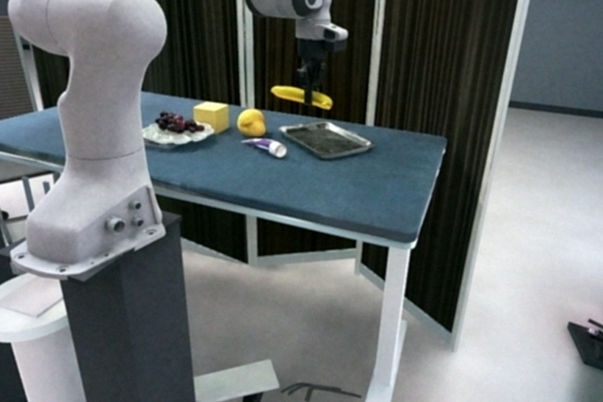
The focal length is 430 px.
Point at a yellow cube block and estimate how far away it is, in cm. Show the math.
Pixel: (205, 110)
Edge pixels: (193, 118), (228, 117)
Apparent span = √((228 - 193)² + (118 - 117)²) = 35 px
Real span ≈ 9.5 cm
Depth = focal length × real span / apparent span = 430 × 9.5 / 35 = 116.7 cm
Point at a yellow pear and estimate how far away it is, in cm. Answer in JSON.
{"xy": [256, 125], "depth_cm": 118.2}
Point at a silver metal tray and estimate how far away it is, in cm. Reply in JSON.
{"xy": [319, 140], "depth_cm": 121.1}
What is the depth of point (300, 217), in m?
0.839
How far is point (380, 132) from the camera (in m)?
1.315
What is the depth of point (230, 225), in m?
1.822
